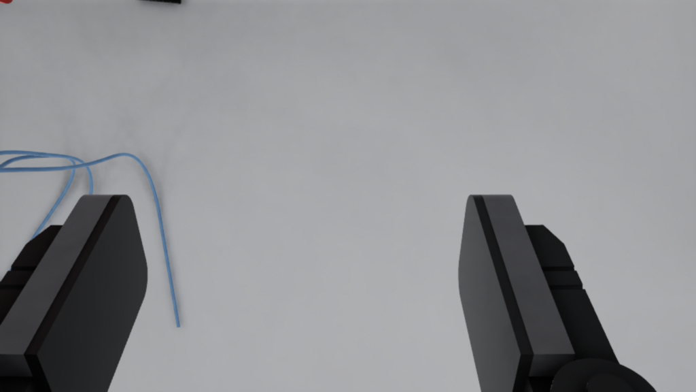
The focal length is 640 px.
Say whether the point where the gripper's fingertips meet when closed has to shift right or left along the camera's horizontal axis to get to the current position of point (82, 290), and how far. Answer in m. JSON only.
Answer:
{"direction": "left", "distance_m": 0.029}

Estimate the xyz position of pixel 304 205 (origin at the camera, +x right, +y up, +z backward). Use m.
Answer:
(-0.040, -0.009, -0.584)

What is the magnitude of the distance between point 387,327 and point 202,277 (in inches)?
7.00

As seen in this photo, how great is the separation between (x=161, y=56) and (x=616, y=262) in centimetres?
44.8

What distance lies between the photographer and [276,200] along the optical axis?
585 mm

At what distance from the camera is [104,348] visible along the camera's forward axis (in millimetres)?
98

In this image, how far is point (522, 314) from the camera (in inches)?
3.26

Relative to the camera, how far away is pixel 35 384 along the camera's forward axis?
80 mm

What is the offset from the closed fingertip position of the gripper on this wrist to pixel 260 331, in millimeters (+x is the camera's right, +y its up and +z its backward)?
(-73, -118, -485)

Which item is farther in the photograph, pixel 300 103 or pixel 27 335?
pixel 300 103

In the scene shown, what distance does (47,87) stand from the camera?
0.59m

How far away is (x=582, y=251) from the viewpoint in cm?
57.0

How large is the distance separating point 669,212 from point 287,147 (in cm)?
34.2

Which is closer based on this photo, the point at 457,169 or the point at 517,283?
the point at 517,283

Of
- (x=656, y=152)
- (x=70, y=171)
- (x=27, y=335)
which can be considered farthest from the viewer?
(x=70, y=171)

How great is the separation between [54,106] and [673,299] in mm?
589

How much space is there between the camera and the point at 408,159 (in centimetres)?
57.3

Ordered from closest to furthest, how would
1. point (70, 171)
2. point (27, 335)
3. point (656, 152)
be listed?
point (27, 335), point (656, 152), point (70, 171)

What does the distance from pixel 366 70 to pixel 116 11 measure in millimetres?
233

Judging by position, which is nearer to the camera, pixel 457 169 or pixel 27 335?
pixel 27 335

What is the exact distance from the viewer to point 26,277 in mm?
95

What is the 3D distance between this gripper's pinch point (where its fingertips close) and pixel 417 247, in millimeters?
475

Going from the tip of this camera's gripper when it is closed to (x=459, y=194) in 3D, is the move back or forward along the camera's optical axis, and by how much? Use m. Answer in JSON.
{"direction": "forward", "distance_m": 0.461}

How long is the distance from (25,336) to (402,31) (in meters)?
0.52

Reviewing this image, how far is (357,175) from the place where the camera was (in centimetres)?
57.8

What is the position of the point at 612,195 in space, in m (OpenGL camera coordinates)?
(0.233, 0.000, -0.564)

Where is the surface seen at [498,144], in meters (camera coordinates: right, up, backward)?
(0.133, 0.045, -0.566)
